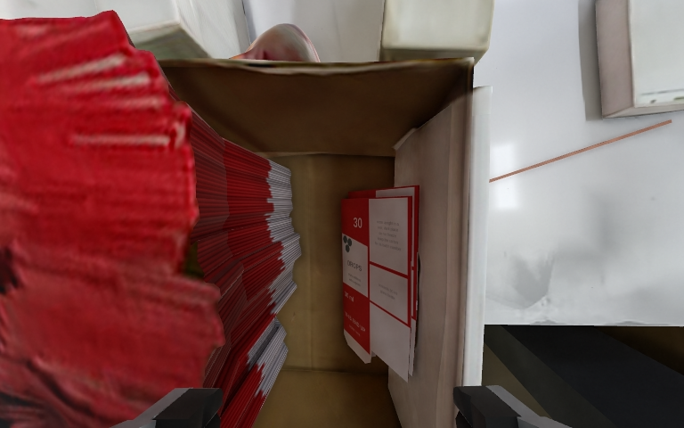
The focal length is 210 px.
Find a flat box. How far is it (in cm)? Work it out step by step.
Position in the image: (377, 226)
Endpoints: (376, 197), (376, 354)
Size in the image = 354 − 197 = 157 px
Real size ≈ 15.6 cm
Distance from the camera = focal length × real size ÷ size in the image = 210 × 15.6 ÷ 157 = 20.9 cm
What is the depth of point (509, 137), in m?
0.246
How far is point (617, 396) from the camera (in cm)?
31.0
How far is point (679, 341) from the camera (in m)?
0.343
